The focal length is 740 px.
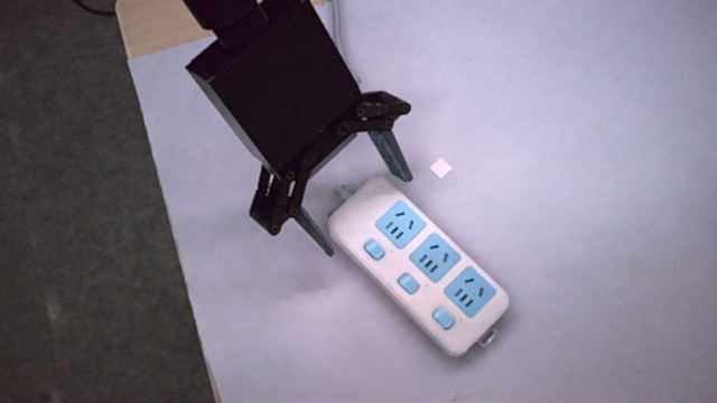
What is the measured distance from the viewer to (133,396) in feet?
4.170

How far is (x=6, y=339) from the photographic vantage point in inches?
51.59

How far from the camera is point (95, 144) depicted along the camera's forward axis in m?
1.421

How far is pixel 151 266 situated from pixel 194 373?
0.209 meters

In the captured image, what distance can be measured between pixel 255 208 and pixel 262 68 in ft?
0.426

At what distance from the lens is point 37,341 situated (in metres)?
1.307

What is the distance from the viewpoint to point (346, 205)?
0.660 meters

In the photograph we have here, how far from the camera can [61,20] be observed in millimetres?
1510

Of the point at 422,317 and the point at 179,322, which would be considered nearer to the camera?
the point at 422,317

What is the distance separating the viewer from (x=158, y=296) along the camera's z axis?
1324 millimetres

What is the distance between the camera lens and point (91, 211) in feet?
4.526

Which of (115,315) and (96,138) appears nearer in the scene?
(115,315)

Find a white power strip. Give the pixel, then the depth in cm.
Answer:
[461, 284], 63.4 cm

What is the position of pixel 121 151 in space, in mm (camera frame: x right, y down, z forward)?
(-452, -95, 1415)

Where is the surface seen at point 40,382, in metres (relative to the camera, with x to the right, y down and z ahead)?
(-0.551, 0.314, 1.285)

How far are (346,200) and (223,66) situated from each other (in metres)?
0.204

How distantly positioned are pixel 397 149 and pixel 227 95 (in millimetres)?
174

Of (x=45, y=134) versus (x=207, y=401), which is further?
(x=45, y=134)
